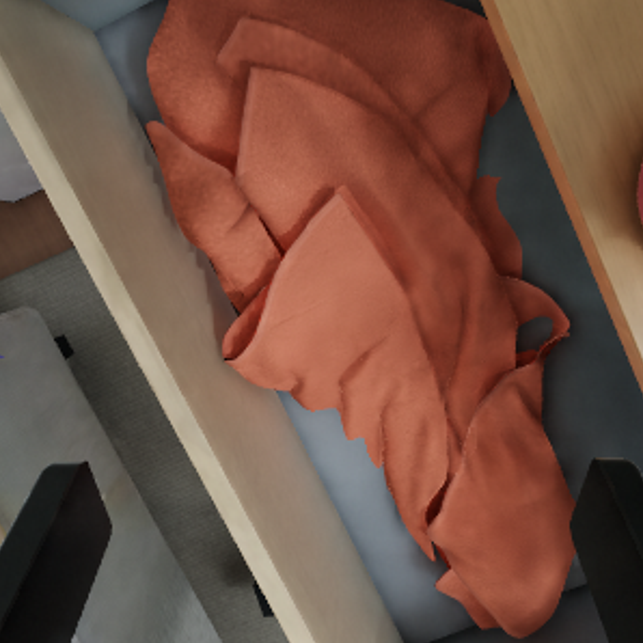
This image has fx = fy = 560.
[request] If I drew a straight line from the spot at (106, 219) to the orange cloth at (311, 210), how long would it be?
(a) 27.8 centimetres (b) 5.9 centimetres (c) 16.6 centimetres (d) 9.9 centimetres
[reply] c
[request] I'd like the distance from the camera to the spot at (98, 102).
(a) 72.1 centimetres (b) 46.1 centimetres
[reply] b
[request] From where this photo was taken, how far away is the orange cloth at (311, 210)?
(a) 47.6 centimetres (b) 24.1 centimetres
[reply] a
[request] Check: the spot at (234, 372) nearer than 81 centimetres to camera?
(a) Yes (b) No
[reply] a
